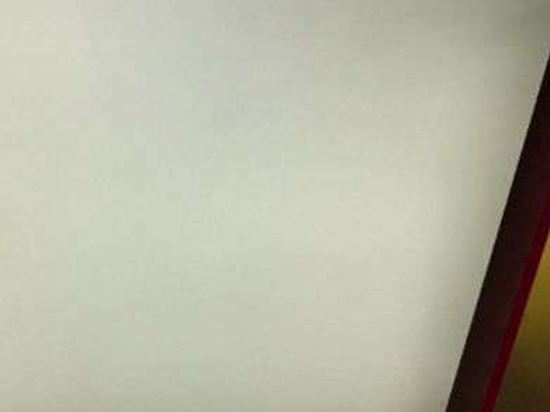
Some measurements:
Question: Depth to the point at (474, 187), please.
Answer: 4.7 cm

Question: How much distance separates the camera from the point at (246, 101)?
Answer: 4.2 cm

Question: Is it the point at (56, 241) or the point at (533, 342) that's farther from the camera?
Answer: the point at (533, 342)

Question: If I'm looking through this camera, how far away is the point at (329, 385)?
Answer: 5.6 cm

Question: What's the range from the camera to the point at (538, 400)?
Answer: 48.8 cm

